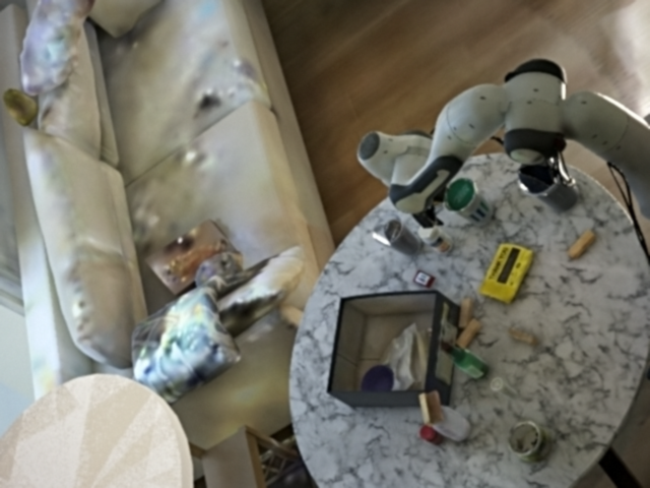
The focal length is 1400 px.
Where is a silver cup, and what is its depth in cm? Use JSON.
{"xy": [478, 205], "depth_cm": 352.4}
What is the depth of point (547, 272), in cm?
341.4
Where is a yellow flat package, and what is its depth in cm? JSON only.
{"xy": [507, 281], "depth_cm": 345.2}
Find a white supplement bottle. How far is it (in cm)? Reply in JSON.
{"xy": [442, 240], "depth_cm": 358.8}
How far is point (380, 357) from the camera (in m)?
3.604
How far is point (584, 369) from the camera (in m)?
3.243
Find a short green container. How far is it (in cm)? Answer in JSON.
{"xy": [526, 433], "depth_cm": 325.7}
